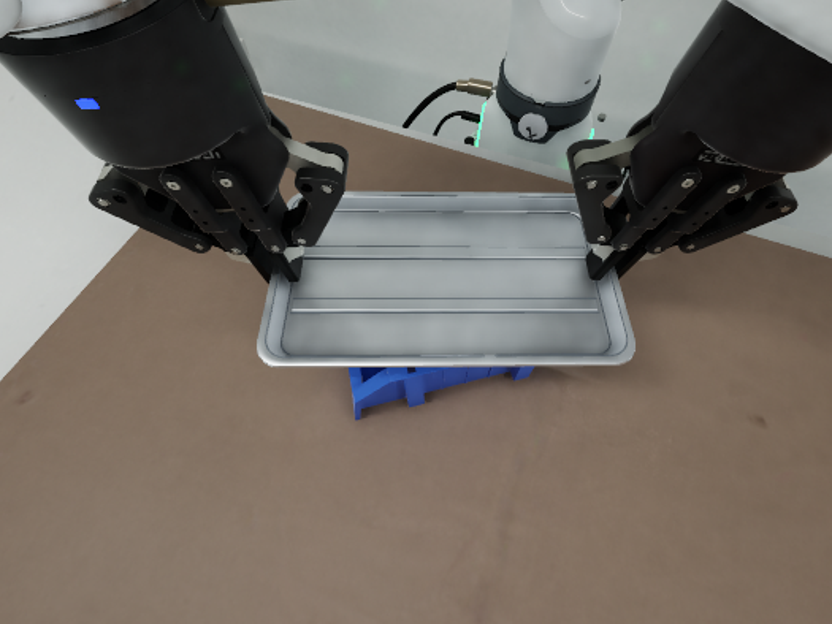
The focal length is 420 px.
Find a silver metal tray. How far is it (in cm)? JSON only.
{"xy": [484, 287], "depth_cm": 29.2}
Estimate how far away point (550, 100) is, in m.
0.464
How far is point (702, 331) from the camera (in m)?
0.382
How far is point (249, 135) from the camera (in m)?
0.179
